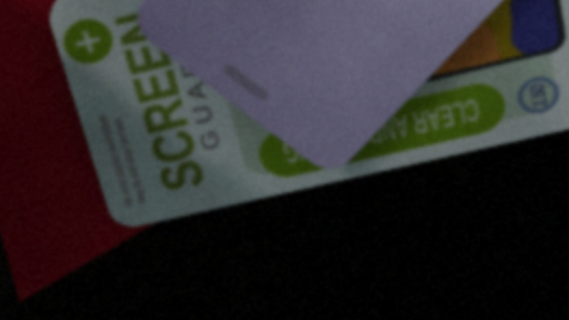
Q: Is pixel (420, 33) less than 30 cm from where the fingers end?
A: Yes.
